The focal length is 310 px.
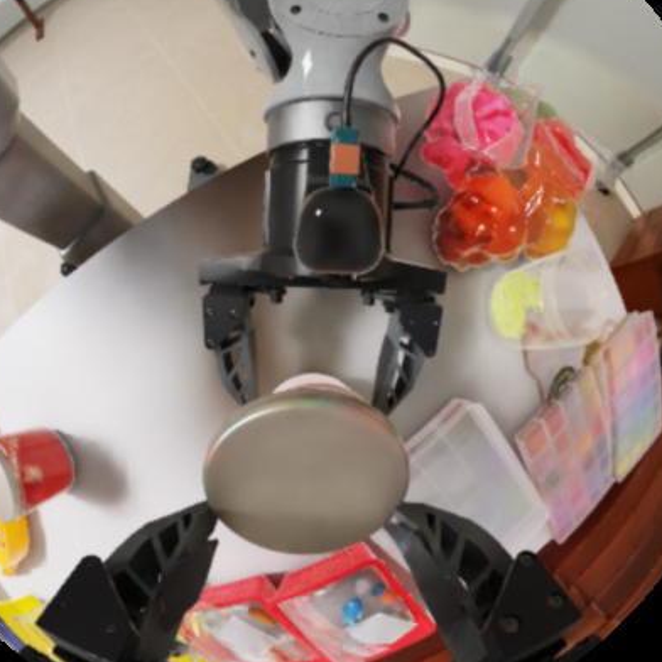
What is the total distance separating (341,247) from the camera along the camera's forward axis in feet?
0.345

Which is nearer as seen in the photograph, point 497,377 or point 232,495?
point 232,495

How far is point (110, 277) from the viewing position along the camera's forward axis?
25.6 centimetres

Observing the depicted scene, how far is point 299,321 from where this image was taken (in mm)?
273

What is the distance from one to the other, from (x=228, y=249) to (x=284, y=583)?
32.8 centimetres

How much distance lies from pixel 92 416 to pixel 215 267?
23.0 cm

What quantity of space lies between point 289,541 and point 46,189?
41.7 cm

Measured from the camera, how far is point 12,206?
201 millimetres

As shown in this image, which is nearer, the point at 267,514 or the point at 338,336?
the point at 267,514

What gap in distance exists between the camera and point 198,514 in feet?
0.330

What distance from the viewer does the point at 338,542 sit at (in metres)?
0.117

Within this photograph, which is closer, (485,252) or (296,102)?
(296,102)

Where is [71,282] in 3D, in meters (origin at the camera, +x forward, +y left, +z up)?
(0.250, 0.276, 0.045)

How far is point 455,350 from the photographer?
286mm

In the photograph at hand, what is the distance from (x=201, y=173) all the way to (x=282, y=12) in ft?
3.359

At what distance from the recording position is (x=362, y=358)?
277 millimetres

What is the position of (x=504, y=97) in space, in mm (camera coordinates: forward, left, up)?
(204, -170, 210)

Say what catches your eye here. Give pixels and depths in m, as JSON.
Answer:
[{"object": "clear plastic jar", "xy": [554, 313], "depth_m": 0.198}, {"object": "rainbow bead organizer box", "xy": [549, 455], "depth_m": 0.268}]
